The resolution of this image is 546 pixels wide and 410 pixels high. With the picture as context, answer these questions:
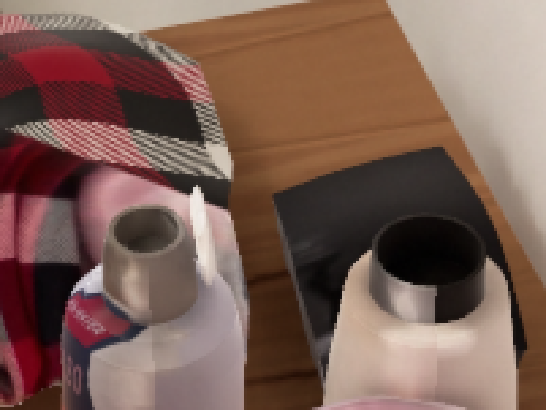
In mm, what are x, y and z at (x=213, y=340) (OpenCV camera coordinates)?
(-27, 61, 1931)

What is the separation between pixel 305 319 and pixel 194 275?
0.150 m

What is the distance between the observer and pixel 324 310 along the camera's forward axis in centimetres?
204.3

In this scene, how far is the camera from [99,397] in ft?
6.350

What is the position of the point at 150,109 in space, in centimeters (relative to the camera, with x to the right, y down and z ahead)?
(-6.2, -4.8, 216.4)

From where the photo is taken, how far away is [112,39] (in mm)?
2234

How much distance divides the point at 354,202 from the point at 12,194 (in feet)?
0.552

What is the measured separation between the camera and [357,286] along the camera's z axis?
1.852 meters

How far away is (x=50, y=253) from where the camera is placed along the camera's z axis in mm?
2048

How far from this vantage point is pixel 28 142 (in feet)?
6.913

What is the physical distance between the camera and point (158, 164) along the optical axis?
211.3 centimetres

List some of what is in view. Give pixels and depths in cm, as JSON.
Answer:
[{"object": "large cream thread cone", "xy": [427, 316], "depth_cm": 183.0}]

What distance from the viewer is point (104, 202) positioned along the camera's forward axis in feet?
6.783
